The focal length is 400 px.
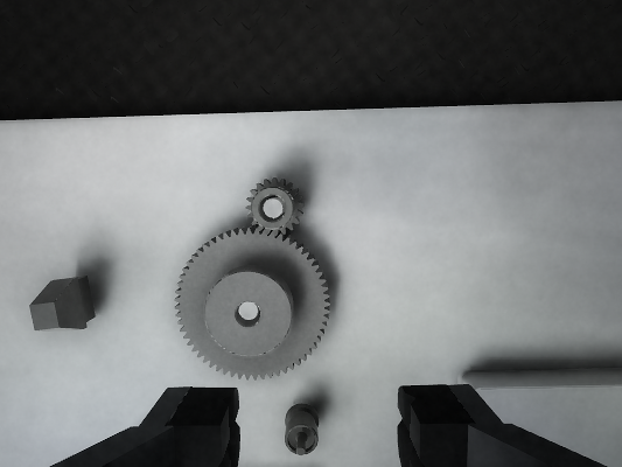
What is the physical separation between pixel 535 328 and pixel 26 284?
0.218 metres

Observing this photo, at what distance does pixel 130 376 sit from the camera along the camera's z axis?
174mm

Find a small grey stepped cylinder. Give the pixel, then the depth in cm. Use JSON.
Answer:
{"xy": [307, 438], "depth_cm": 16.3}

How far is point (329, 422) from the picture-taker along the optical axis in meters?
0.176

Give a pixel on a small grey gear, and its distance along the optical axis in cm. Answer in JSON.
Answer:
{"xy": [277, 225], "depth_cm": 14.6}

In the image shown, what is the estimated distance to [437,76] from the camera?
16.7cm

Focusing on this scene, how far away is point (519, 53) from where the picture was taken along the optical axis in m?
0.166

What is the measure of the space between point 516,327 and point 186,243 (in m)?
0.145

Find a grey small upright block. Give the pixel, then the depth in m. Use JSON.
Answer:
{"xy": [65, 297], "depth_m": 0.150}

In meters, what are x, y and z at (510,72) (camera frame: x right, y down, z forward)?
(0.082, -0.066, 0.167)

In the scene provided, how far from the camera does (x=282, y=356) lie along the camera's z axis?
6.39 inches

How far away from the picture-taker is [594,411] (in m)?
0.162

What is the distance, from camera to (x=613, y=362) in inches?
6.83

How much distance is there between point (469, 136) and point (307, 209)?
0.072 meters

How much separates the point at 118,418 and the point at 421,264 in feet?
0.490

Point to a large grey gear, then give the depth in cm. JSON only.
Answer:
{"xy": [299, 304], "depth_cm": 16.0}

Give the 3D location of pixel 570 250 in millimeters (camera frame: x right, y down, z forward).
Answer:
(108, 7, 168)

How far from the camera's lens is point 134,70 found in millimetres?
166
